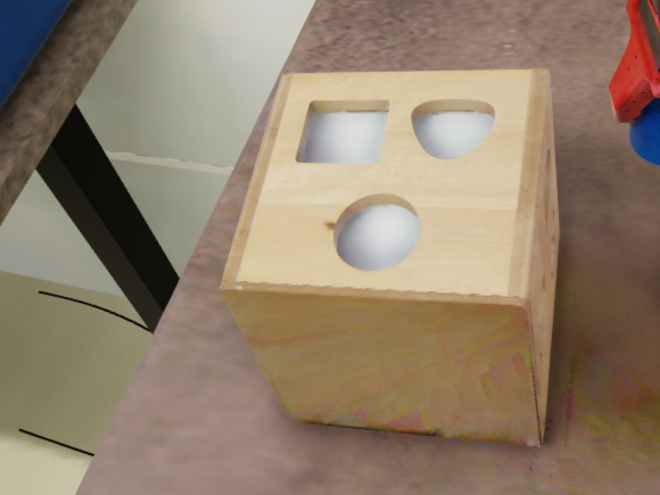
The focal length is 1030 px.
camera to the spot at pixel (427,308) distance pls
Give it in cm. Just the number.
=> 44.7
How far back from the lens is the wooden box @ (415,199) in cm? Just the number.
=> 47.3
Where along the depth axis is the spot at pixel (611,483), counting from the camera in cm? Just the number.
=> 52.3
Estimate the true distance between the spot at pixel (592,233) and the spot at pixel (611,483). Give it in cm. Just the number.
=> 15.3
